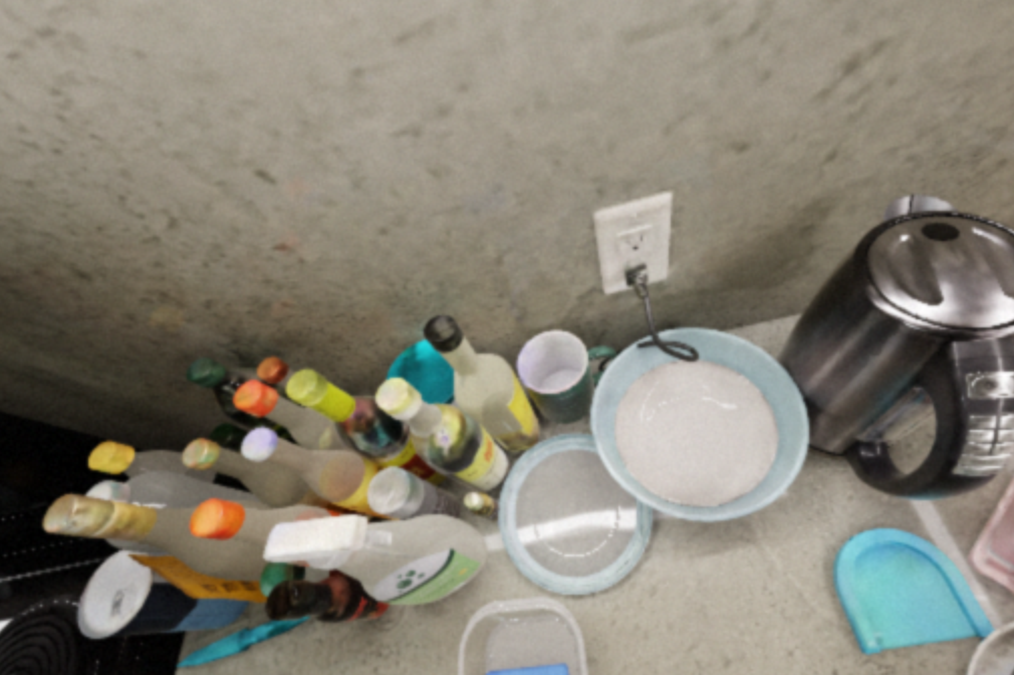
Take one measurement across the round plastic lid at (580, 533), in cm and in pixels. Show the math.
Real size ≈ 18.7 cm
Endpoints: (519, 460), (619, 580)
Apparent size = √((619 − 519)² + (580 − 460)²) = 156 px
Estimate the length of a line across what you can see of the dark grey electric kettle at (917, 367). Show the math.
Real size ≈ 24.2 cm
Endpoints: (853, 470), (1006, 225)
Apparent size = √((1006 − 853)² + (470 − 225)²) = 289 px
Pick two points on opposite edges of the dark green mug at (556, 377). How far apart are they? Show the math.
Real size ≈ 10.8 cm
Endpoints: (540, 411), (576, 337)
Apparent size = √((576 − 540)² + (411 − 337)²) = 82 px
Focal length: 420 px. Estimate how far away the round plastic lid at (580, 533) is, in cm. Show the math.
Depth = focal length × real size ÷ apparent size = 420 × 18.7 ÷ 156 = 50.3 cm
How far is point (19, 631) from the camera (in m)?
0.545
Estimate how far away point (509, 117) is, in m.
0.300
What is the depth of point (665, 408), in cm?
52.9
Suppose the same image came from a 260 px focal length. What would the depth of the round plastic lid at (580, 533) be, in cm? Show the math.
Depth = focal length × real size ÷ apparent size = 260 × 18.7 ÷ 156 = 31.2 cm
